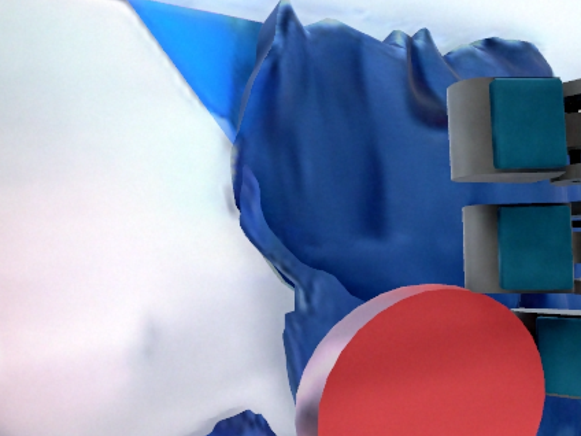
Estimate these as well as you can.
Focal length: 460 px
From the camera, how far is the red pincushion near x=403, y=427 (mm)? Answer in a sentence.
The red pincushion near x=403, y=427 sits about 108 mm away.
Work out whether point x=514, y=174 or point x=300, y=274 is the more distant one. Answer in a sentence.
Point x=300, y=274 is farther.
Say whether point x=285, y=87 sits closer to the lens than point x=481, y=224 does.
no
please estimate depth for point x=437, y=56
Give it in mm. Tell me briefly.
Roughly 337 mm.
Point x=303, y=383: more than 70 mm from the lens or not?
yes
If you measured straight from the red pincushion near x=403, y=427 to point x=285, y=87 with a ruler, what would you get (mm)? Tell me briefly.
approx 181 mm
